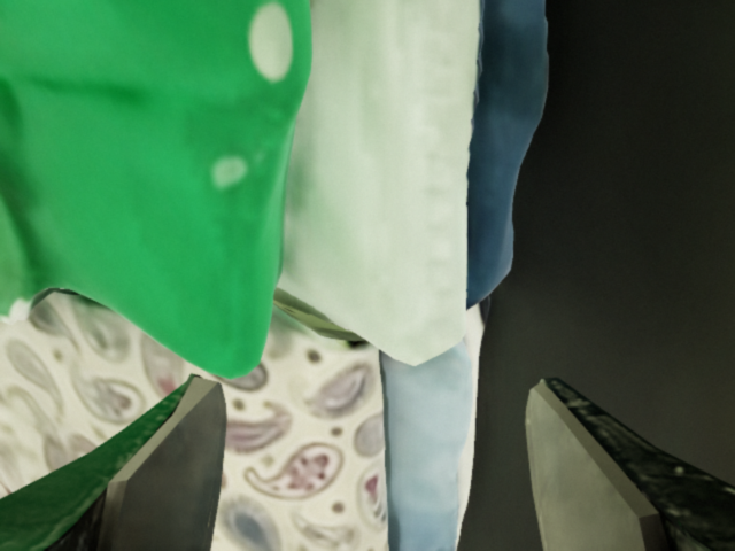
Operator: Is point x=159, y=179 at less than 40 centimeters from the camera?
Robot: yep
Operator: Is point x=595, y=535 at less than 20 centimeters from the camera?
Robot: yep
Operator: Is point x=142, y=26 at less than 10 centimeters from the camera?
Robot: nope
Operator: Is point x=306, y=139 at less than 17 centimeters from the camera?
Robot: nope
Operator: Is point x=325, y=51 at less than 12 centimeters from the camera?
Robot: nope
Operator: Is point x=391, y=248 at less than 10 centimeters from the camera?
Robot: nope
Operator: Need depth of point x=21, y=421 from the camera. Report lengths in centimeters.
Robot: Close to 31.8 centimeters.
